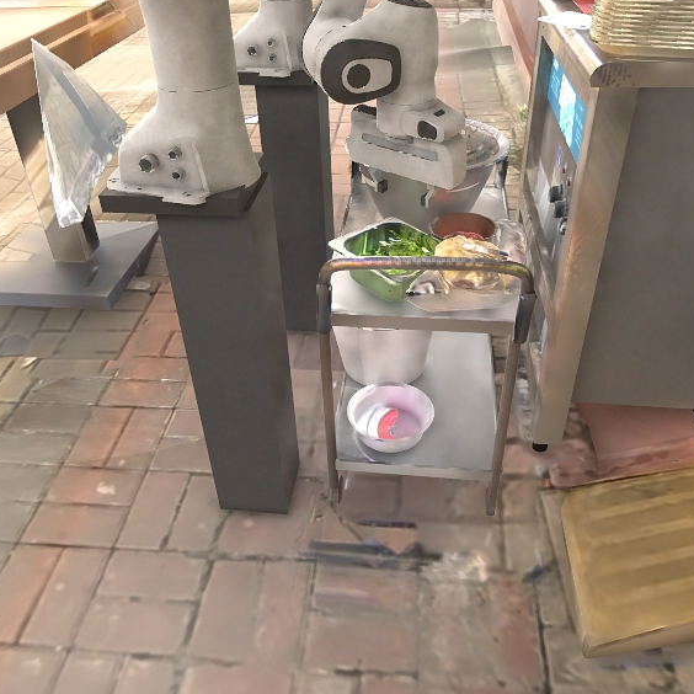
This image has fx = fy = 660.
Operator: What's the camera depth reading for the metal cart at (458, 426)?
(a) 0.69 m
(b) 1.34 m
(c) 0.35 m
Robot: b
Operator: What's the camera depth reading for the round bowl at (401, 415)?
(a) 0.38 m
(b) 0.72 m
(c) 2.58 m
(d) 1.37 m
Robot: d
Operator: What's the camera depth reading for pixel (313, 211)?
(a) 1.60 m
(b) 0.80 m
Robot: a
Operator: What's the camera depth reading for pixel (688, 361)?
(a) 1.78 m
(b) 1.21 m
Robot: b
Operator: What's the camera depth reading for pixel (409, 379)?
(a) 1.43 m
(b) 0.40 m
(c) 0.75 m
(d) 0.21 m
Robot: a
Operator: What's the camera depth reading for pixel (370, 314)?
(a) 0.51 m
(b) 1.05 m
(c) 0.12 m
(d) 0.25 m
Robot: b
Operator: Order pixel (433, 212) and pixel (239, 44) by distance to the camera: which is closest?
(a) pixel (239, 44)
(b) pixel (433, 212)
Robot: b
